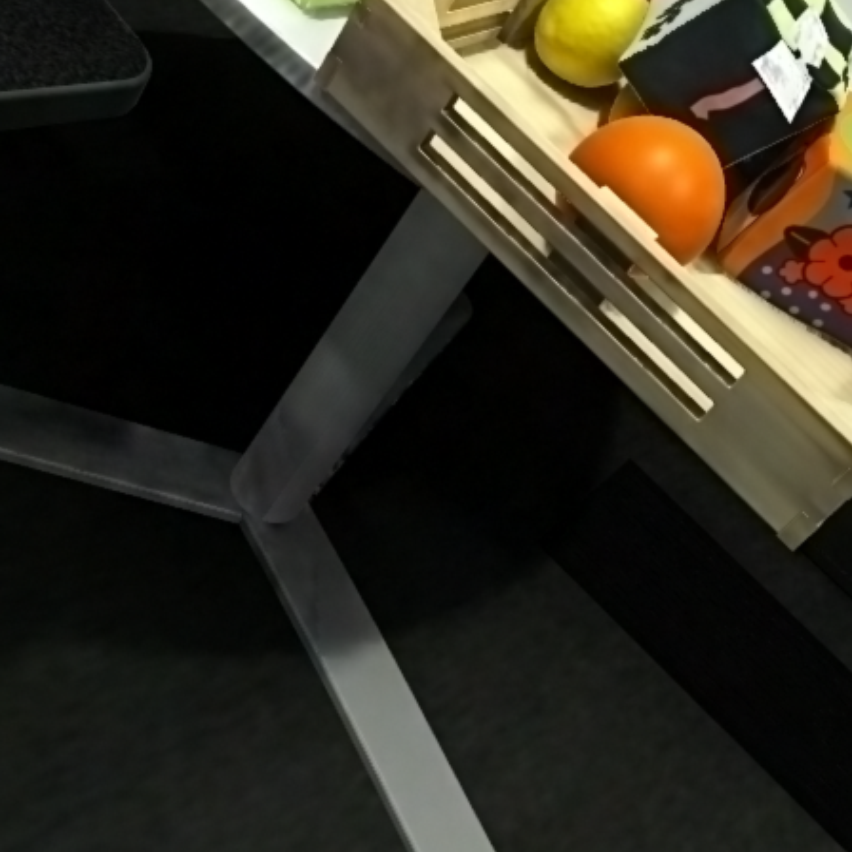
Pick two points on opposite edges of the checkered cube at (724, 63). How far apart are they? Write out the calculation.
Actual span ≈ 10.1 cm
Edges: (646, 108), (834, 3)
Span in the image = √((834 − 646)² + (108 − 3)²) = 215 px
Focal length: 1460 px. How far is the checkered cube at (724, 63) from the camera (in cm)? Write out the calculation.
Distance = focal length × actual span / span in the image = 1460 × 10.1 / 215 = 68.6 cm
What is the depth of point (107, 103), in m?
0.475
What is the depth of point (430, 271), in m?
1.224
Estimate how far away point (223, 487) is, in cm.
143.0
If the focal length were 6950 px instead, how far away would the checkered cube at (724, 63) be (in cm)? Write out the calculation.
Distance = focal length × actual span / span in the image = 6950 × 10.1 / 215 = 326.5 cm
